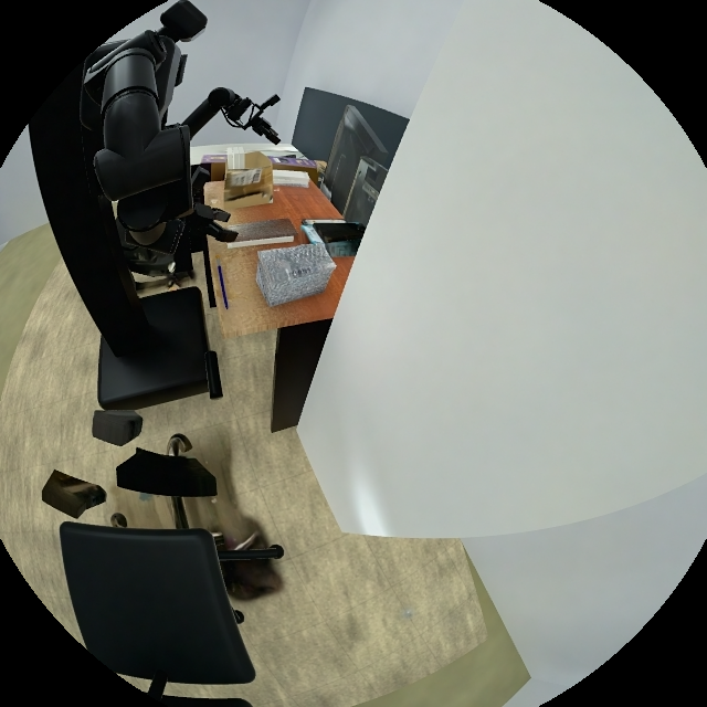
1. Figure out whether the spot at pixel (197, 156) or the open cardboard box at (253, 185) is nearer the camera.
The open cardboard box at (253, 185)
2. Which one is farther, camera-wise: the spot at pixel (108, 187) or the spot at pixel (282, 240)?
The spot at pixel (282, 240)
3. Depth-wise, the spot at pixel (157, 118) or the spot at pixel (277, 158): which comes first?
The spot at pixel (157, 118)
